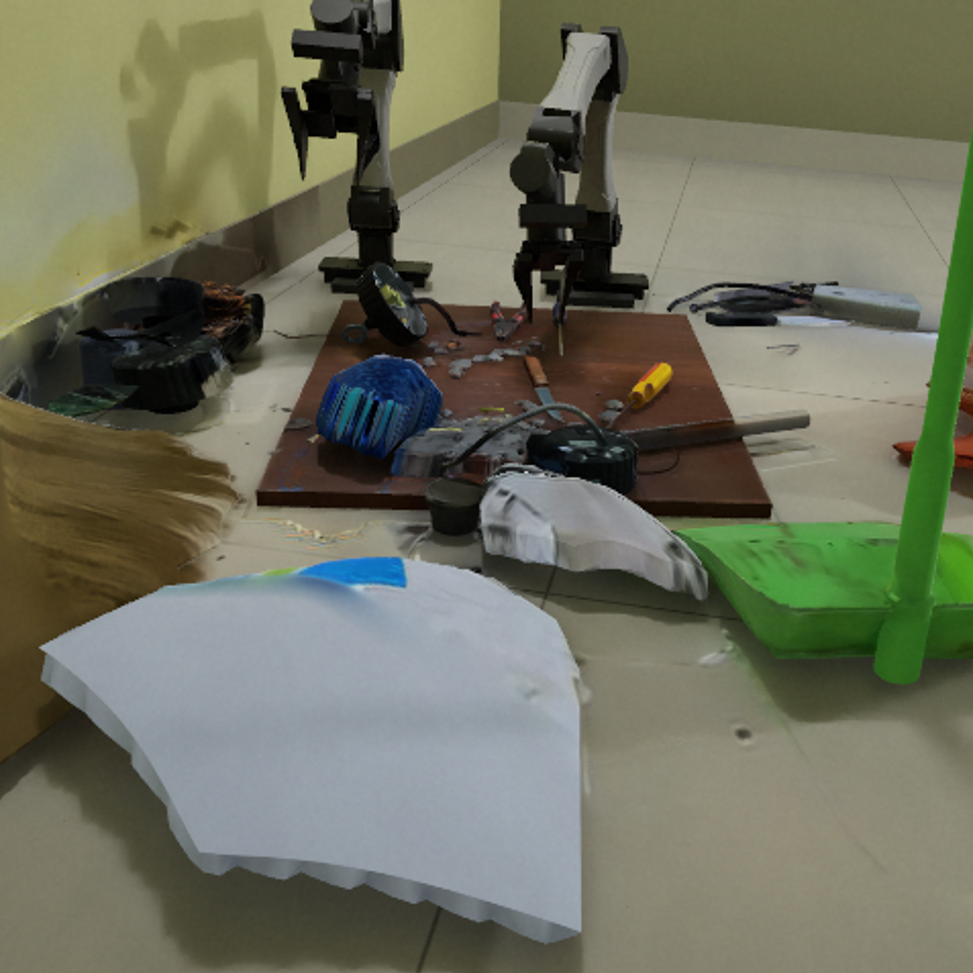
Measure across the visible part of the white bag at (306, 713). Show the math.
Physical size ≈ 40.3 cm
Opposite edges: (45, 659), (579, 771)
Size in the image = √((579 − 45)² + (771 − 659)²) = 546 px
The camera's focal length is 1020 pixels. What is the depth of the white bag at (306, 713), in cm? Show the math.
Depth = focal length × physical size ÷ size in the image = 1020 × 40.3 ÷ 546 = 75.3 cm
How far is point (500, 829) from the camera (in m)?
0.676
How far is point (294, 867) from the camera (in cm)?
62.2
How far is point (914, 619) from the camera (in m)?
0.859
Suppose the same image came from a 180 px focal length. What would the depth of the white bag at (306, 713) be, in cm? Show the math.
Depth = focal length × physical size ÷ size in the image = 180 × 40.3 ÷ 546 = 13.3 cm
